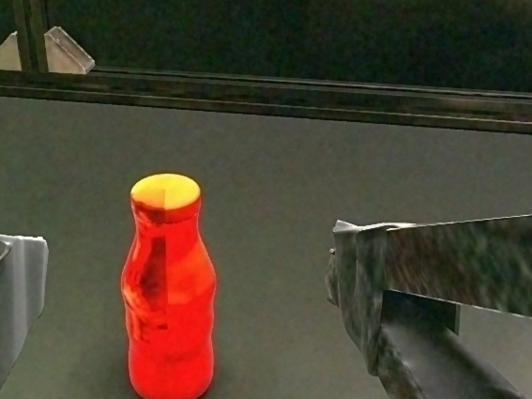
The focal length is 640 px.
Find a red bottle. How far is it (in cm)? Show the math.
Pixel: (164, 364)
Opposite edges: (125, 307), (212, 307)
Apparent span = 212 - 125 = 87 px
Actual span ≈ 2.7 cm
Depth = focal length × actual span / apparent span = 640 × 2.7 / 87 = 19.9 cm
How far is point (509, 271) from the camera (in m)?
0.065
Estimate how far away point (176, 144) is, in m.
0.386
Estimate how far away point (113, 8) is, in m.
0.434
